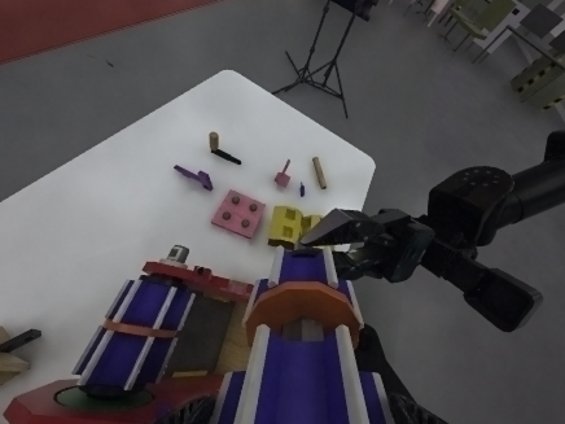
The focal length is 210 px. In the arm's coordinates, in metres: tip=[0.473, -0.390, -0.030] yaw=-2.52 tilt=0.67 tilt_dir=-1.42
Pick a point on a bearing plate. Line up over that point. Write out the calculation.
Bearing plate: at (66, 397)
Going straight down, the gripper lands at: (295, 371)
Error right in the picture: about -0.147 m
Error up in the picture: about -0.033 m
Picture right, in the arm's axes = (cos(yaw), sin(yaw)) = (cos(-2.52), sin(-2.52)) = (-0.813, -0.582)
Picture up, in the arm's axes = (-sin(yaw), cos(yaw)) = (0.582, -0.813)
Move = error right * picture right + error up * picture up = -0.147 * (-0.813, -0.582) + (-0.033) * (0.582, -0.813) = (0.100, 0.112) m
New position = tip + move = (0.473, -0.390) + (0.100, 0.112) = (0.573, -0.278) m
Distance to move = sqrt(0.100^2 + 0.112^2) = 0.150 m
Lined up before moving (within 0.02 m)? 0.150 >= 0.02, so no
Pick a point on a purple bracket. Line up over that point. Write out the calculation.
Purple bracket: at (205, 176)
Going straight down, the gripper lands at: (295, 371)
Error right in the picture: about -0.115 m
Error up in the picture: about 0.274 m
Picture right, in the arm's axes = (cos(yaw), sin(yaw)) = (cos(-2.52), sin(-2.52)) = (-0.813, -0.582)
Picture up, in the arm's axes = (-sin(yaw), cos(yaw)) = (0.582, -0.813)
Move = error right * picture right + error up * picture up = -0.115 * (-0.813, -0.582) + 0.274 * (0.582, -0.813) = (0.253, -0.156) m
New position = tip + move = (0.473, -0.390) + (0.253, -0.156) = (0.726, -0.546) m
Distance to move = sqrt(0.253^2 + (-0.156)^2) = 0.297 m
Lined up before moving (within 0.02 m)? 0.297 >= 0.02, so no
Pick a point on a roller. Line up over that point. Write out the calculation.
Roller: at (131, 323)
Going straight down, the gripper lands at: (295, 371)
Error right in the picture: about -0.117 m
Error up in the picture: about 0.019 m
Picture right, in the arm's axes = (cos(yaw), sin(yaw)) = (cos(-2.52), sin(-2.52)) = (-0.813, -0.582)
Picture up, in the arm's axes = (-sin(yaw), cos(yaw)) = (0.582, -0.813)
Move = error right * picture right + error up * picture up = -0.117 * (-0.813, -0.582) + 0.019 * (0.582, -0.813) = (0.106, 0.053) m
New position = tip + move = (0.473, -0.390) + (0.106, 0.053) = (0.579, -0.337) m
Distance to move = sqrt(0.106^2 + 0.053^2) = 0.119 m
Lined up before moving (within 0.02 m)? 0.119 >= 0.02, so no
